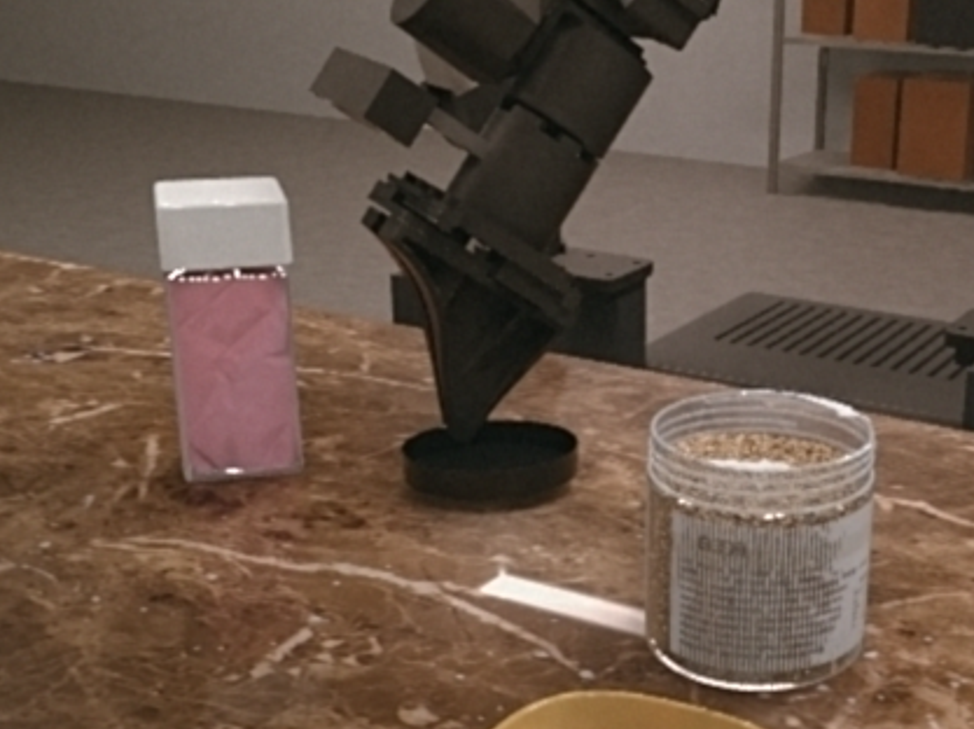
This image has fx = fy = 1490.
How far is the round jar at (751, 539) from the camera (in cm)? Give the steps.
Physical size ≈ 8.3 cm
Edges: (645, 535), (870, 544)
Size in pixels = √((870 - 645)² + (544 - 535)²) = 225 px
Distance = focal length · physical size / size in pixels = 1490 · 8.3 / 225 = 55.0 cm
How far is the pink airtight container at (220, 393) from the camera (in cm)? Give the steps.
Physical size ≈ 10.3 cm
Edges: (225, 268), (241, 478)
Size in pixels = √((241 - 225)² + (478 - 268)²) = 211 px
Distance = focal length · physical size / size in pixels = 1490 · 10.3 / 211 = 72.7 cm
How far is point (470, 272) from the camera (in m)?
0.71
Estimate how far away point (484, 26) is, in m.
0.67
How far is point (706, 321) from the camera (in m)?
1.32
